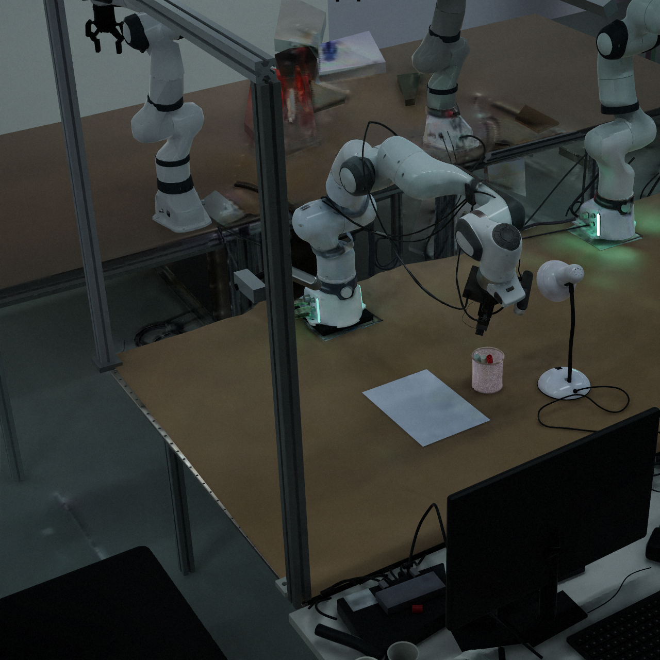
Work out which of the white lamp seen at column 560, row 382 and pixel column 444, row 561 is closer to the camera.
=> Pixel column 444, row 561.
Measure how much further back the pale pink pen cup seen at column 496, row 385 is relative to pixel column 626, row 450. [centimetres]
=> 84 centimetres.
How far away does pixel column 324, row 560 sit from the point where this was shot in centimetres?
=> 299 centimetres.
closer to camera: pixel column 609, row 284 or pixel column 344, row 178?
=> Pixel column 344, row 178.
